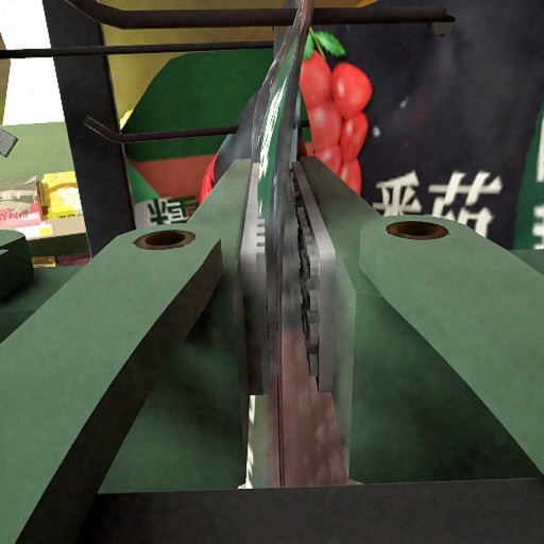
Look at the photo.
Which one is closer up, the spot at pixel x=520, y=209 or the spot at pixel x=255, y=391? the spot at pixel x=255, y=391
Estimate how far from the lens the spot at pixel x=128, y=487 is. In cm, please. about 5.1 centimetres
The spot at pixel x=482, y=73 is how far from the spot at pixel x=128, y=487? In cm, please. about 13.6 centimetres
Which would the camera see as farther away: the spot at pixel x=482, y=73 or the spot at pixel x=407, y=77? the spot at pixel x=407, y=77
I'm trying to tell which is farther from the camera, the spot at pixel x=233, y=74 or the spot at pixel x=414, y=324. the spot at pixel x=233, y=74
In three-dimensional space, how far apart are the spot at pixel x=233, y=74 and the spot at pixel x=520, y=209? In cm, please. about 30.5 centimetres
